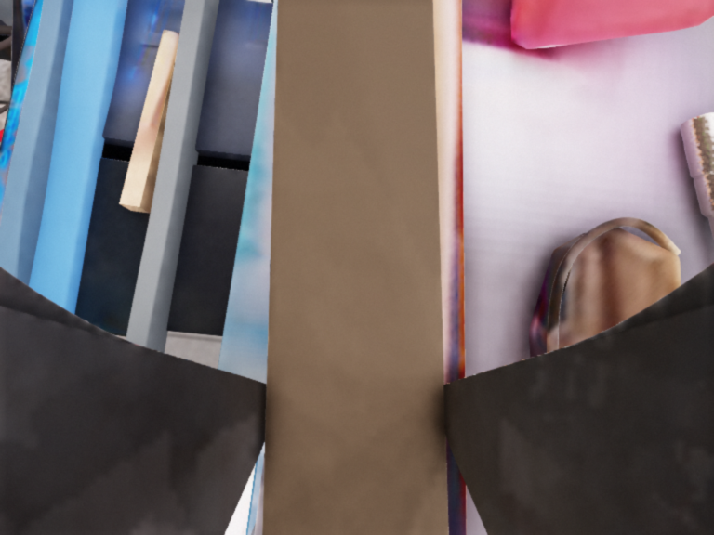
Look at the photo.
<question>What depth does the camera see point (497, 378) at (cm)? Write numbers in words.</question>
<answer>Six centimetres.</answer>
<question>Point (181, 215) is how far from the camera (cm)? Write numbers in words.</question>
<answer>Thirty-seven centimetres.</answer>
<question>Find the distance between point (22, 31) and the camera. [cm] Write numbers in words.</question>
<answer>Forty centimetres.</answer>
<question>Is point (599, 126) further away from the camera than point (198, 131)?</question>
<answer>Nope.</answer>
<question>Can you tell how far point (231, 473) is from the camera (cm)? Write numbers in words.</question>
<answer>Seven centimetres.</answer>
